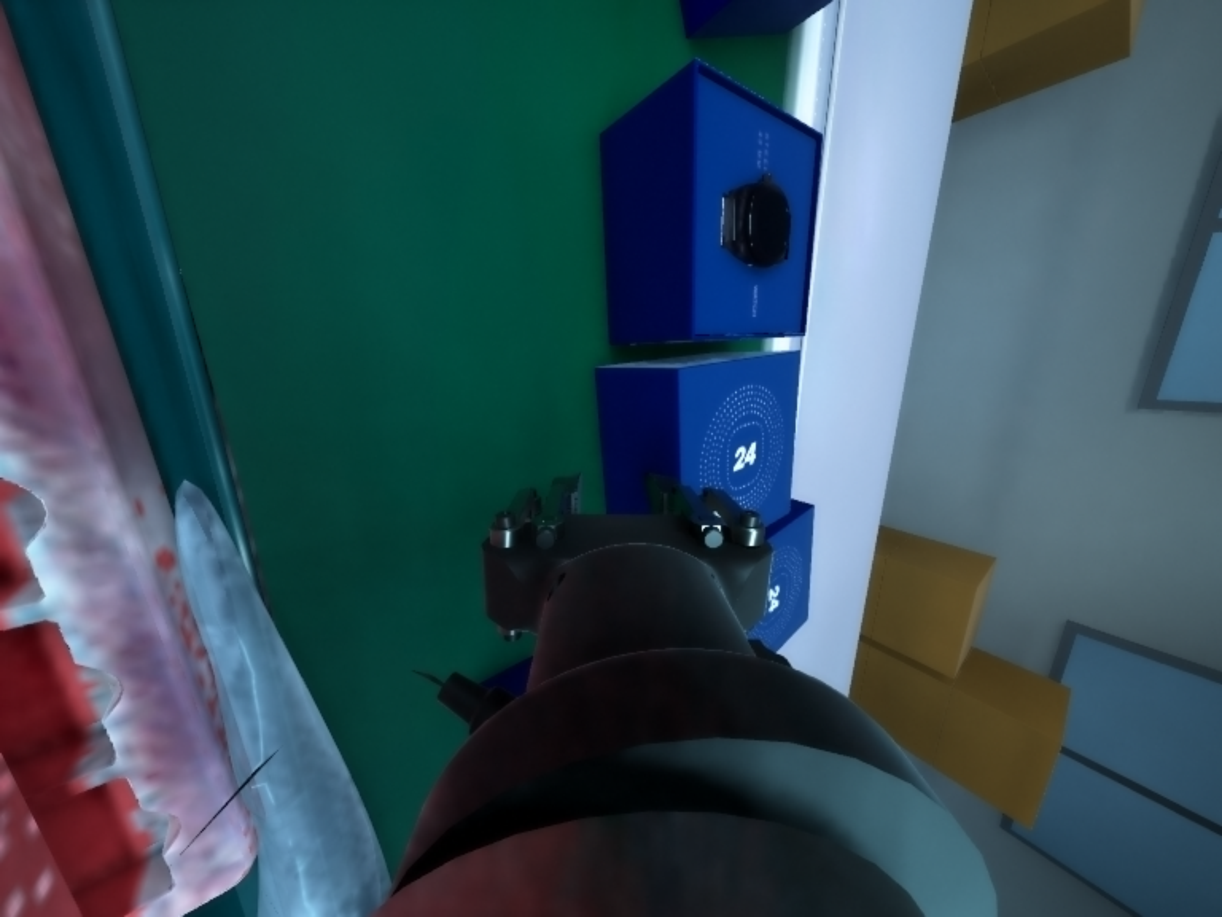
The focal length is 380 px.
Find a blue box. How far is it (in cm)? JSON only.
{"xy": [715, 140], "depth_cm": 19.1}
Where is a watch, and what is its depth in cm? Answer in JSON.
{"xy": [745, 207], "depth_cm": 20.5}
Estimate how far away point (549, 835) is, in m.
0.030
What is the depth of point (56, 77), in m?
0.121
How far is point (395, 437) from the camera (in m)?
0.193
